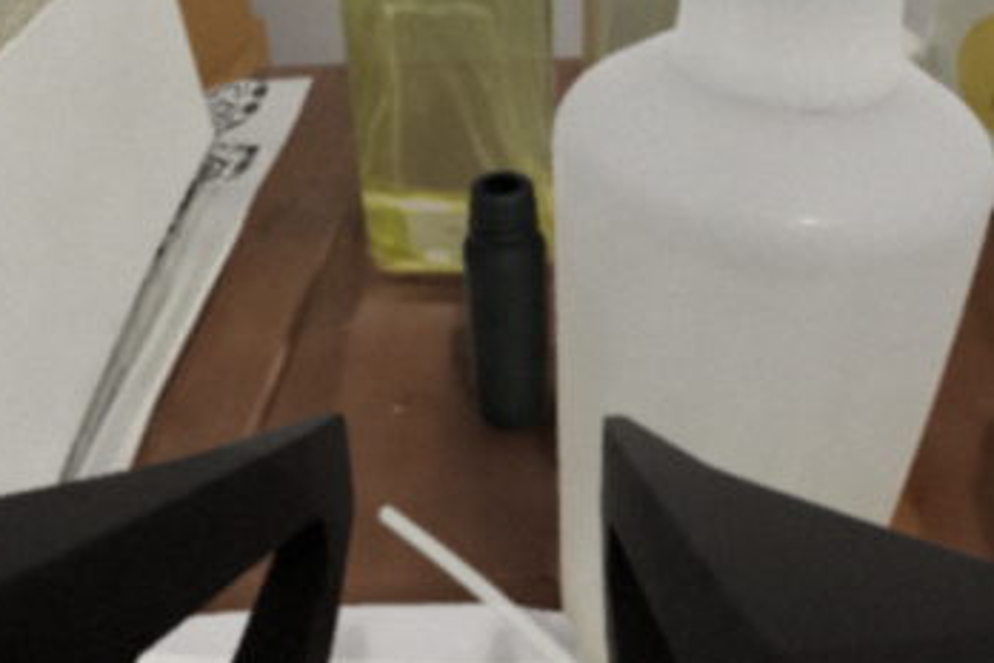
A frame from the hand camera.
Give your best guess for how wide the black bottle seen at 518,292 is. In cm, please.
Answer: 2.3
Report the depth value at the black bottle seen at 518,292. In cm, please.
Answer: 25.3
